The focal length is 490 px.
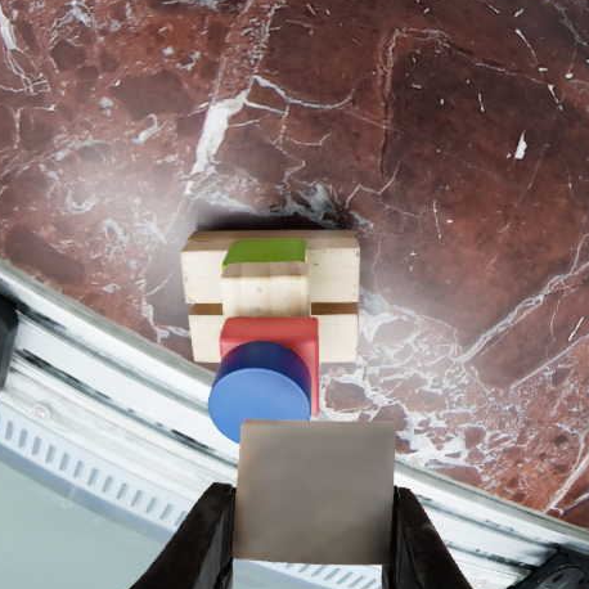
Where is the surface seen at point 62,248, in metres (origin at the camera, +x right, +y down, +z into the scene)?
(-0.120, -0.024, 0.231)

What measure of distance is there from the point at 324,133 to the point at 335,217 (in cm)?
3.9

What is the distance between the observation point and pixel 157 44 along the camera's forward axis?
191mm

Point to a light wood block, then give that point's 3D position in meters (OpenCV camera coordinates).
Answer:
[238,287], at (-0.018, -0.002, 0.156)

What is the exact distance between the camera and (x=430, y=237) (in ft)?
0.727

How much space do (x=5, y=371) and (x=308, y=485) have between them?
0.240 meters

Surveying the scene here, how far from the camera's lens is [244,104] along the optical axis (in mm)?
201

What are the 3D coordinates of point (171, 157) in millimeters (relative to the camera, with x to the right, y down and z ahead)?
(-56, -63, 212)

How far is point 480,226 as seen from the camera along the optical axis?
8.59 inches

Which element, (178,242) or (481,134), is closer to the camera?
(481,134)

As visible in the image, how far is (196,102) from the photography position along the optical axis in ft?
0.661

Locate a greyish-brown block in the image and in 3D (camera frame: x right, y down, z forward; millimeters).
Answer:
(288,467), at (-1, 32, 87)

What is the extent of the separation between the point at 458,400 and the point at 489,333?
0.143 feet

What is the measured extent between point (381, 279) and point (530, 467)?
0.170m

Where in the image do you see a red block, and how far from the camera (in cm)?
(284, 328), 15.1 cm

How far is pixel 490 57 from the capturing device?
18.7 centimetres

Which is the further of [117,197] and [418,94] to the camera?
[117,197]

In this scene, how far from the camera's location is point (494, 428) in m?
0.265

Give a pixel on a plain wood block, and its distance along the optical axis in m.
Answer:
(305,235), 0.214 m

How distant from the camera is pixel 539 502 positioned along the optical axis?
291 mm

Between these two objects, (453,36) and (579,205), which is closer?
(453,36)
